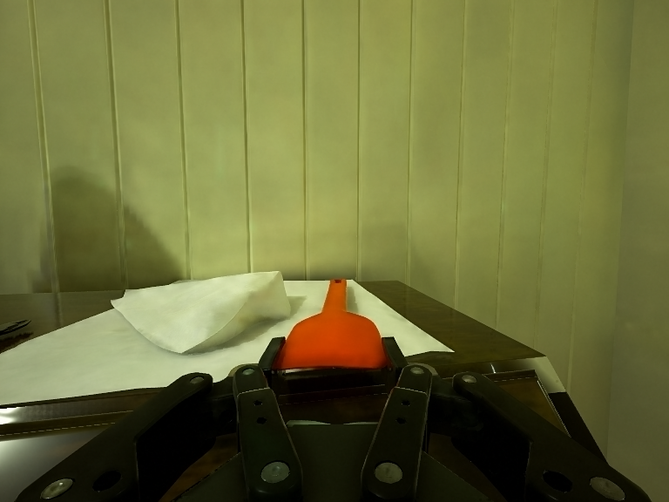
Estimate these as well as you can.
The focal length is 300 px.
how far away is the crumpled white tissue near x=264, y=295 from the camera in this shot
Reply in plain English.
I'd say 25.5 centimetres.
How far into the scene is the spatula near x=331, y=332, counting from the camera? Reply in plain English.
It's roughly 17.1 centimetres from the lens.
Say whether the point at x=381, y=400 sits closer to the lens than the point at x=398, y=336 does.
Yes.
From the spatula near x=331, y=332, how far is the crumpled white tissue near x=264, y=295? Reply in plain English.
10.3 centimetres
